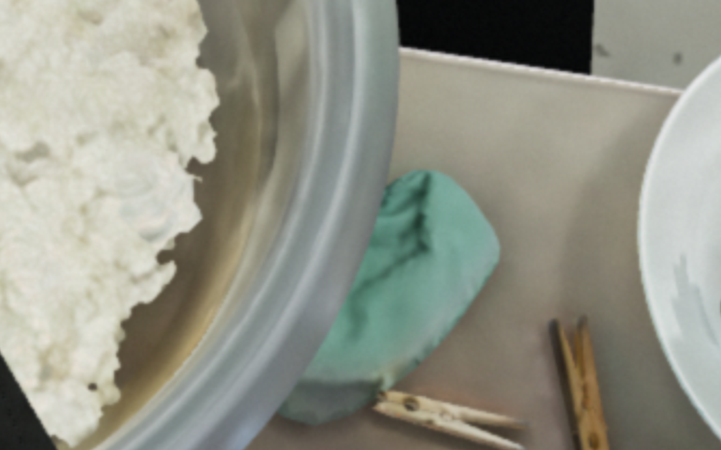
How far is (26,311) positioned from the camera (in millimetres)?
575

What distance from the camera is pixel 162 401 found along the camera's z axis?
476 millimetres

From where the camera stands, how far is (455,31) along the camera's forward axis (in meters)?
1.311

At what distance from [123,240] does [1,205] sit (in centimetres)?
5.9

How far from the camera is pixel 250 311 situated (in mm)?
483

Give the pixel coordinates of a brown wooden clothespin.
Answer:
(575, 395)

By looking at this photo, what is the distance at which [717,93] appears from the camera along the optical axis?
0.691 m

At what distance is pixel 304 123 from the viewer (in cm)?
51.7

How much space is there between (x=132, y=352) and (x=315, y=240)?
0.181 metres

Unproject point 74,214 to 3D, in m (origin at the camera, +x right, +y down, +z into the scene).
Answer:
(-0.133, -0.005, 0.610)

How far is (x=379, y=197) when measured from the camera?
1.635ft

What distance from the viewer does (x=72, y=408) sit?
1.938ft

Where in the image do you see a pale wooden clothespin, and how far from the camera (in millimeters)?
(455, 414), 654 millimeters

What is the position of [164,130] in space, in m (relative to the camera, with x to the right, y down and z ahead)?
(-0.095, -0.046, 0.640)

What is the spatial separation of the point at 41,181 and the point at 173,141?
0.071 metres
